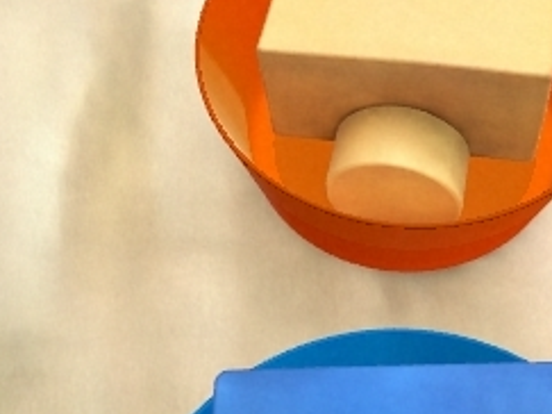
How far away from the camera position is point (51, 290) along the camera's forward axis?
0.285 m

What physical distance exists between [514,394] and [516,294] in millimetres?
94

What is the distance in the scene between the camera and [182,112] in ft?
1.033

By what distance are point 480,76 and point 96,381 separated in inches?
5.26

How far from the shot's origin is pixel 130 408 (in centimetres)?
26.4

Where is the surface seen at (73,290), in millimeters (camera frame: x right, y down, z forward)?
(-58, 24, 285)

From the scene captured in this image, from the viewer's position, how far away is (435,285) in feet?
0.905

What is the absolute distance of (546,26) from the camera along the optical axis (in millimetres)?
243

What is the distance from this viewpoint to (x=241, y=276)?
0.282 meters

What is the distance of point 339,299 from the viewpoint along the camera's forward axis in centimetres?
27.6

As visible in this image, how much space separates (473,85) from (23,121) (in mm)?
150

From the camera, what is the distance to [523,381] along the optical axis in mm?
183

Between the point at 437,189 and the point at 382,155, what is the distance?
1.8 cm

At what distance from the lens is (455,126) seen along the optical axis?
260 mm

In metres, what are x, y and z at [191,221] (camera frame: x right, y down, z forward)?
(-0.025, 0.005, 0.293)

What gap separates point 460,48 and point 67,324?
0.135 meters

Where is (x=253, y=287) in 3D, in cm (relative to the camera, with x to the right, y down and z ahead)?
(-0.6, 2.4, 28.0)
